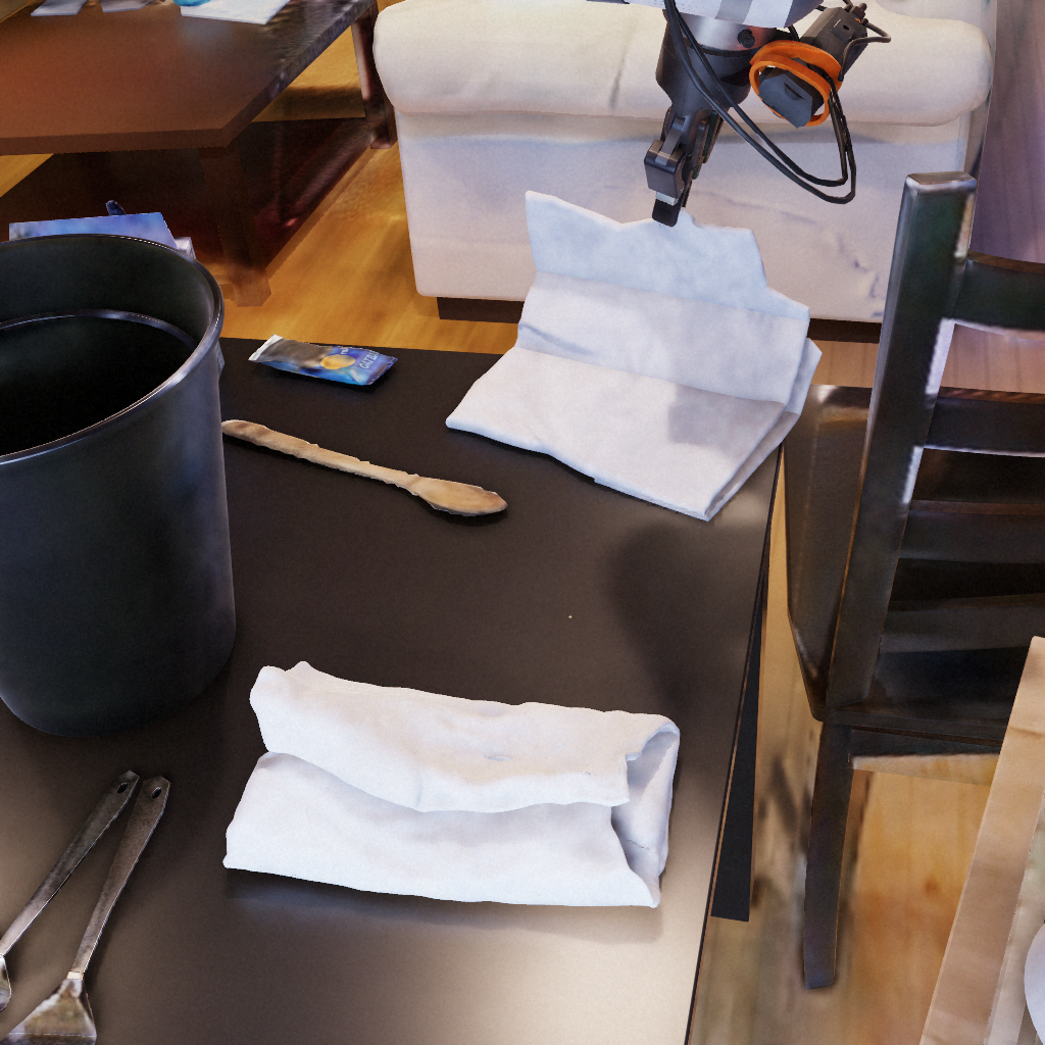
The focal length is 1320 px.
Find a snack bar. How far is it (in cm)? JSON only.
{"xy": [270, 353], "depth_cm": 128.0}
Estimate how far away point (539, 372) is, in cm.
121.9
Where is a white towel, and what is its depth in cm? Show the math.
Position in the image: (651, 365)
Edges: (524, 303), (804, 402)
Size in the image = √((804 − 524)² + (402 − 303)²) = 297 px
Actual size ≈ 28.2 cm
Distance from the camera = focal length × actual size / size in the image = 1320 × 28.2 / 297 = 125.3 cm
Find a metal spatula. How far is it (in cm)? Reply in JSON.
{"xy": [70, 997], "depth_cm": 75.3}
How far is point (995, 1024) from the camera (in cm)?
68.1
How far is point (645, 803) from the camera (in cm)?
80.3
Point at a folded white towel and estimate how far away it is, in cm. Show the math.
Position in the image: (431, 765)
Edges: (257, 764), (668, 826)
Size in the image = √((668 − 257)² + (826 − 764)²) = 416 px
Actual size ≈ 25.8 cm
Distance from the camera = focal length × actual size / size in the image = 1320 × 25.8 / 416 = 81.9 cm
